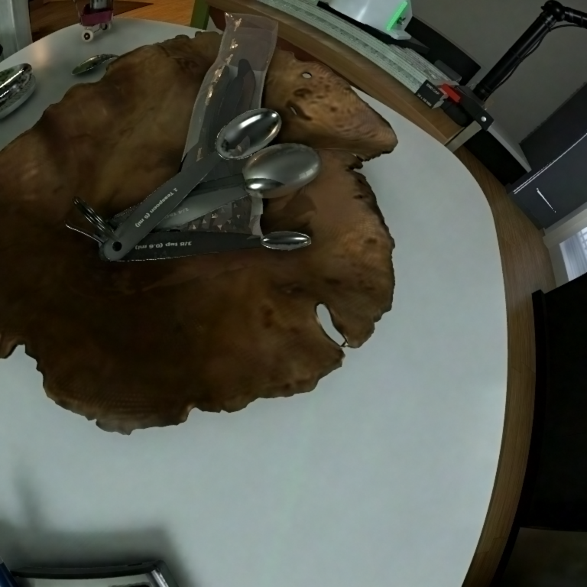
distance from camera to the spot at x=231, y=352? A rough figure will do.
around 10 centimeters
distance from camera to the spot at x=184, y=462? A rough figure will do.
around 11 centimeters
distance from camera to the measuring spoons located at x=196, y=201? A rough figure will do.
around 13 centimeters
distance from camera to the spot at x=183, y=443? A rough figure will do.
around 12 centimeters
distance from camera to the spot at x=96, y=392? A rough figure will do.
around 7 centimeters
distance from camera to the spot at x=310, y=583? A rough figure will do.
around 10 centimeters
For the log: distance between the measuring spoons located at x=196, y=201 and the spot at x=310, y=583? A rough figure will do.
around 22 centimeters
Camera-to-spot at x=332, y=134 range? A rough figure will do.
around 19 centimeters
